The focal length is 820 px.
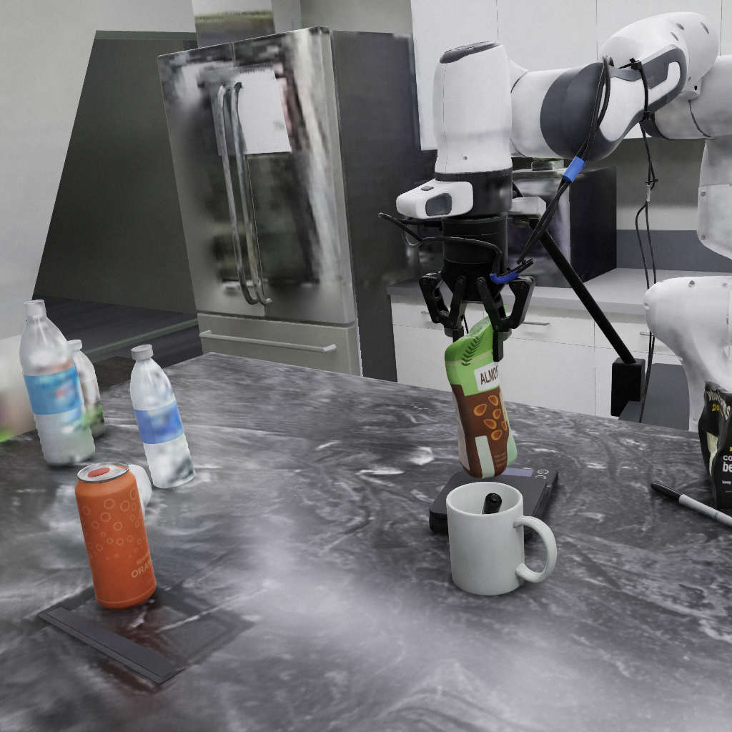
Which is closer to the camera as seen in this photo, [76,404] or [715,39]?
[715,39]

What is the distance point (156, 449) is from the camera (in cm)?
120.2

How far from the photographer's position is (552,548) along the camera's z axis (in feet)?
2.77

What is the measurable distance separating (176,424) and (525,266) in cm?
57.5

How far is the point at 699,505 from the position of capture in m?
1.00

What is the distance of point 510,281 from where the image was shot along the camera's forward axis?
3.137 feet

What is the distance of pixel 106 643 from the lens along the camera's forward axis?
0.85 metres

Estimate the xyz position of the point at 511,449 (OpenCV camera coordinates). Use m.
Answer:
(0.182, 0.104, 1.032)

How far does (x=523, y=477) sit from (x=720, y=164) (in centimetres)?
56.6

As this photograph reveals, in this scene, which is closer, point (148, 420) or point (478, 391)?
point (478, 391)

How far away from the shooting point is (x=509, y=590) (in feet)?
2.87

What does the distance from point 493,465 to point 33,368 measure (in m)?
0.73

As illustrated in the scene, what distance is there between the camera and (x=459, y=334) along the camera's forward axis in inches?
39.59

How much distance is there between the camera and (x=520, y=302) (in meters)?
0.95

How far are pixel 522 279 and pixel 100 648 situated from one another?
0.61 metres

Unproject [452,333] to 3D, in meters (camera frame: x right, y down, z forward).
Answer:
(0.106, -0.040, 1.004)
